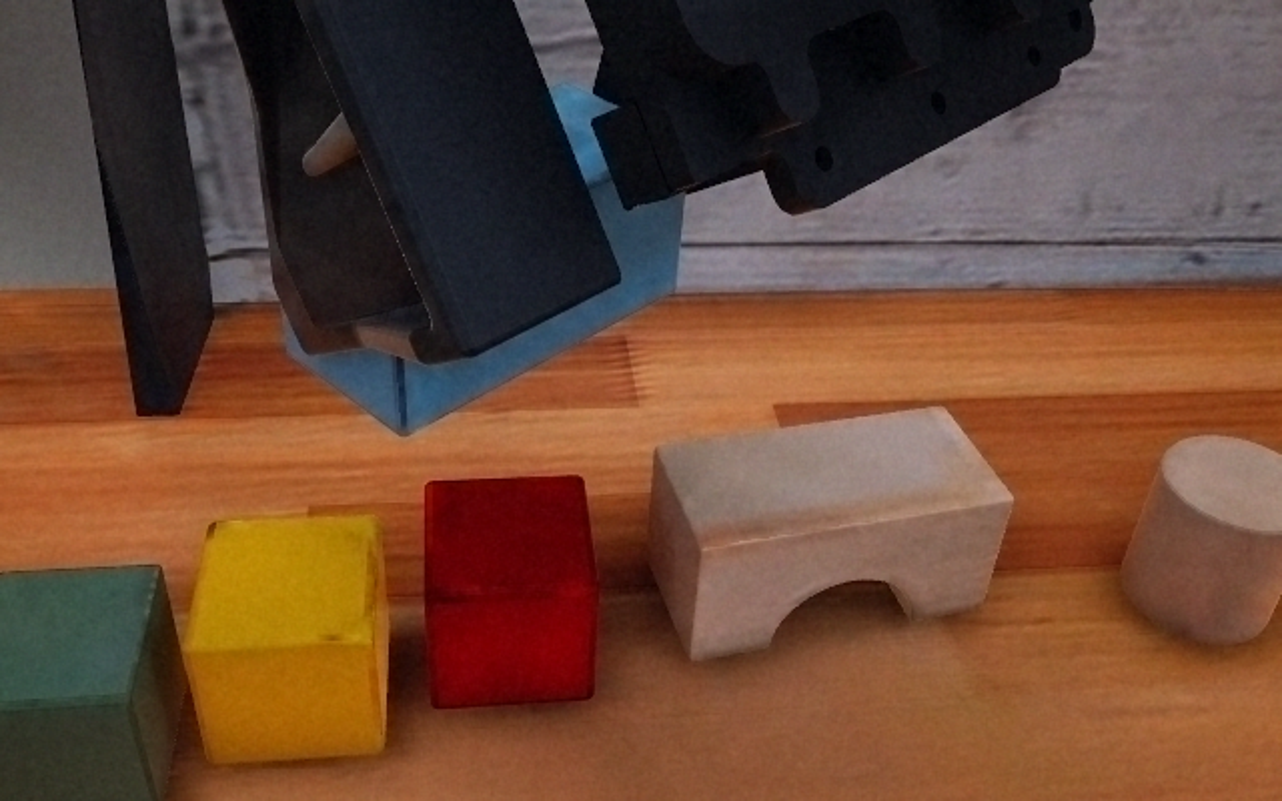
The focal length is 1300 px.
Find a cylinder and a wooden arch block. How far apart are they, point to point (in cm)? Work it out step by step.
Cylinder: pixel (1208, 483), depth ≈ 24.5 cm
Wooden arch block: pixel (914, 523), depth ≈ 23.6 cm
Gap across the image ≈ 5.8 cm
Depth gap = 24.5 - 23.6 = 0.9 cm
Distance = √(gap across the image² + depth gap²) = √(5.8² + 0.9²) = 5.9 cm
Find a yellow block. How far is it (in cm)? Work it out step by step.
Position in the image: (261, 605)
Edge pixels: (280, 518), (290, 760)
Apparent span = √((290 - 280)² + (760 - 518)²) = 242 px
Real span ≈ 4.1 cm
Distance = focal length × real span / apparent span = 1300 × 4.1 / 242 = 22.0 cm
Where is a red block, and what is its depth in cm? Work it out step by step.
Position in the image: (537, 611)
Edge pixels: (506, 478), (516, 704)
Apparent span = √((516 - 506)² + (704 - 478)²) = 226 px
Real span ≈ 4.0 cm
Distance = focal length × real span / apparent span = 1300 × 4.0 / 226 = 23.0 cm
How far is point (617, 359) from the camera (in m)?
0.320
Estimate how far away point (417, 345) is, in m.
0.123
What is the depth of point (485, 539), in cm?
22.3
